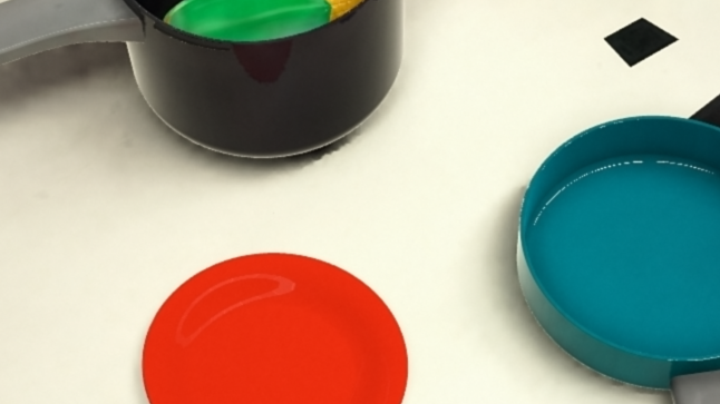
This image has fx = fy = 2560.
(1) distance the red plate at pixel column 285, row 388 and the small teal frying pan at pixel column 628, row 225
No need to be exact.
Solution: 15 centimeters
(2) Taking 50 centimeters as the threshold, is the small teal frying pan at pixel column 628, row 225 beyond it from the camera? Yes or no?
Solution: yes
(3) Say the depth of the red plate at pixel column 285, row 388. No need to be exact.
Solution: 95 centimeters
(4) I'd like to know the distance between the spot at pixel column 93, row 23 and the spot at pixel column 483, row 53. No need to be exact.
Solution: 18 centimeters
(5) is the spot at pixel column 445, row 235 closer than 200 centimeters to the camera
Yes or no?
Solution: yes
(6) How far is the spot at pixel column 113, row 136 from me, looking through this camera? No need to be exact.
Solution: 101 centimeters
